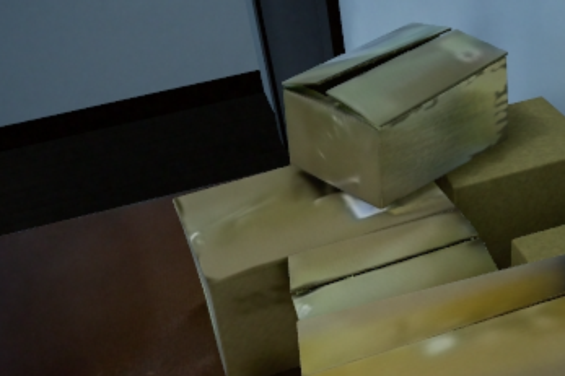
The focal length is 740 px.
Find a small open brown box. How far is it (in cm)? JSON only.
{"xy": [381, 148], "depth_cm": 41.9}
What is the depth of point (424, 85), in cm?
43.3
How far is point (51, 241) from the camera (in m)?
0.625
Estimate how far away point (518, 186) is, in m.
0.473
